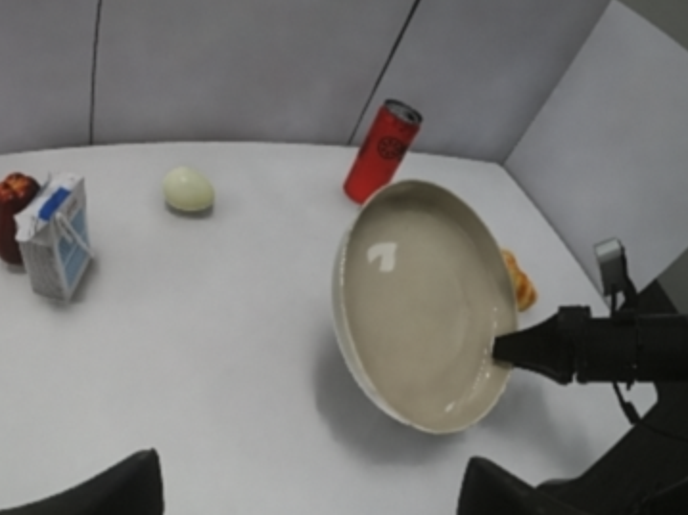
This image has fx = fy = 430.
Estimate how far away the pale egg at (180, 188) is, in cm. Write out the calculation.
Real size ≈ 5.5 cm
Edges: (162, 188), (212, 188)
Apparent size = 212 − 162 = 50 px
Distance = focal length × real size ÷ apparent size = 430 × 5.5 ÷ 50 = 47.3 cm
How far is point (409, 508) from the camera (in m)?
0.349
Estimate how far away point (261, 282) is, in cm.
45.3
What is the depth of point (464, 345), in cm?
37.4
